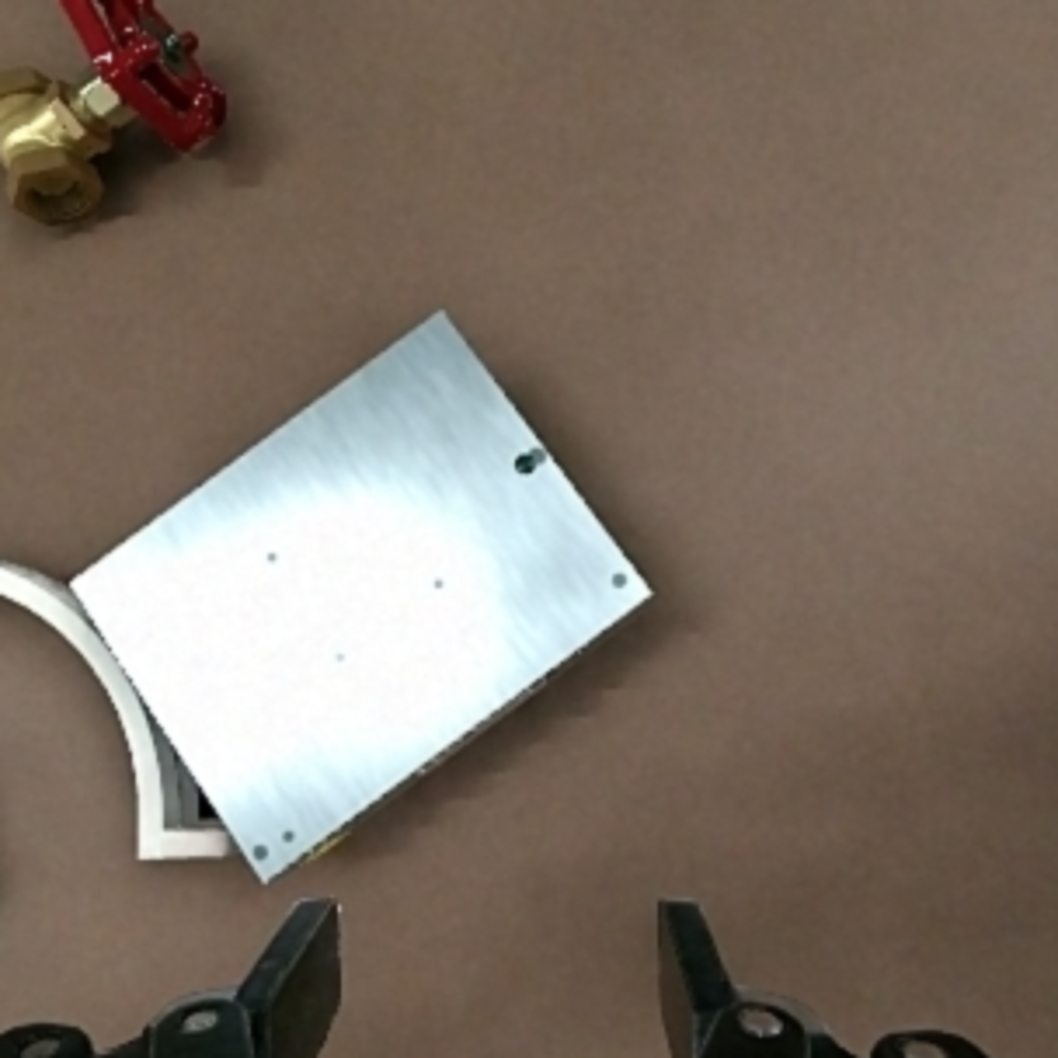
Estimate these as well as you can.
- Would you mind estimating how wide the silver metal box near column 231, row 610 is in cm? Just the number.
= 12.8
- Farther one, the brass valve near column 60, row 193 or the silver metal box near column 231, row 610?
= brass valve
